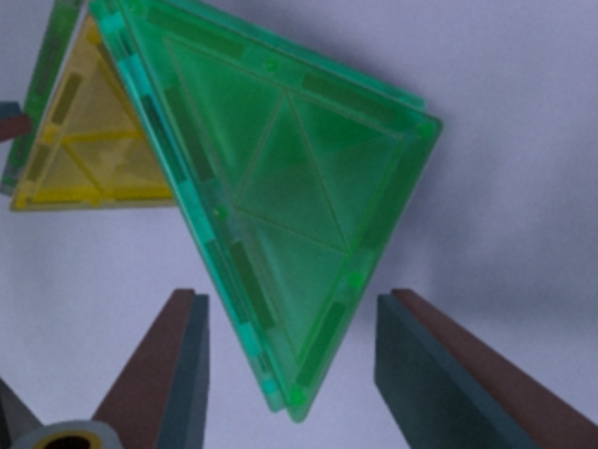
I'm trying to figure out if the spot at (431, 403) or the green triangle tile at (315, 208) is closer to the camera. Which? The spot at (431, 403)
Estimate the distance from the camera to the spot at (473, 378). 7.9 centimeters
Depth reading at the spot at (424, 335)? 9.5 centimeters
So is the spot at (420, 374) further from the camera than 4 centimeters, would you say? Yep
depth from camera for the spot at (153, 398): 6.7 centimeters
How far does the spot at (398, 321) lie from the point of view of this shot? 10.4 centimeters
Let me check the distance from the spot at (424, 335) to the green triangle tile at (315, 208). 3.7 centimeters
